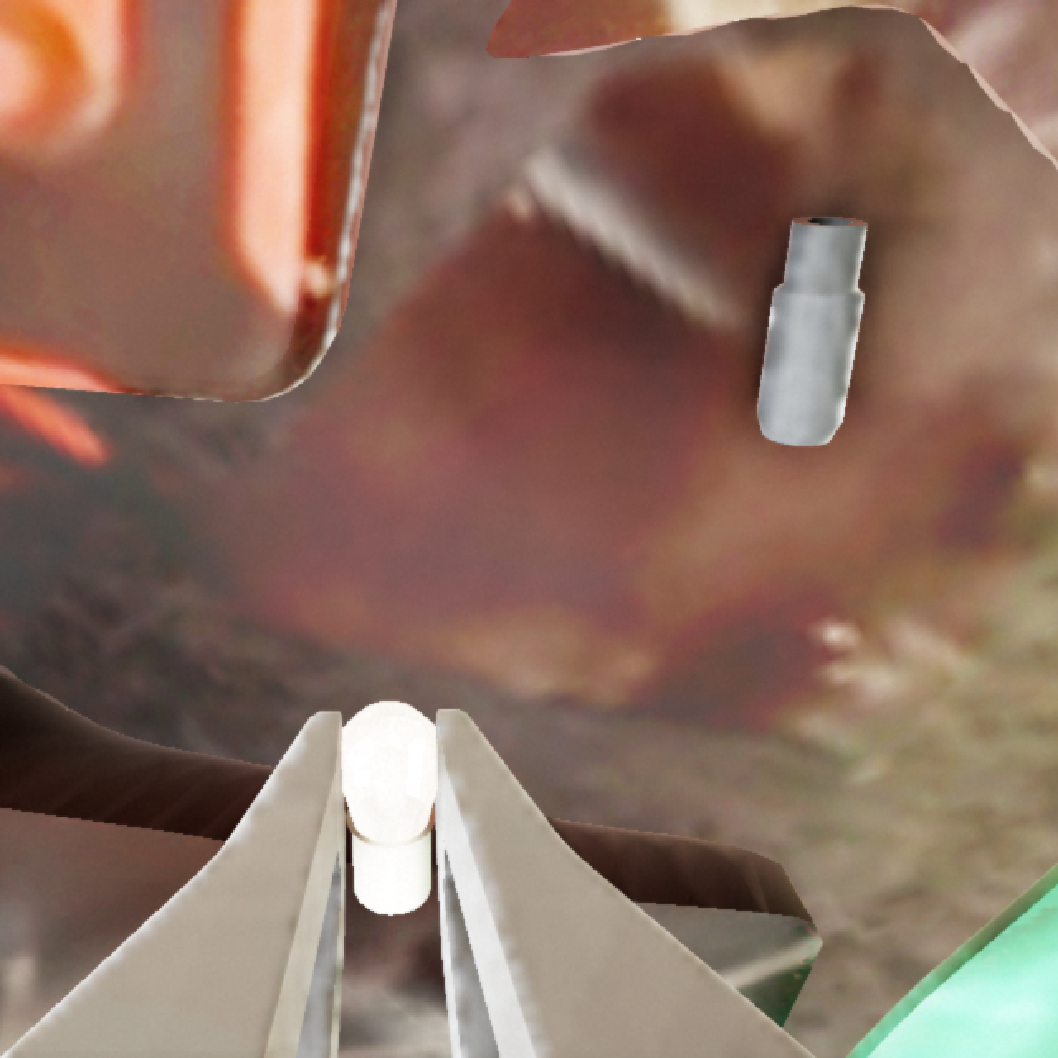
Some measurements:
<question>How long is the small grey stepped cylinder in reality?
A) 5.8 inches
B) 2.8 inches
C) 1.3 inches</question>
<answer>C</answer>
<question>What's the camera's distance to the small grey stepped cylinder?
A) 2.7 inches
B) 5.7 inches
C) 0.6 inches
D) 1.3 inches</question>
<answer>B</answer>
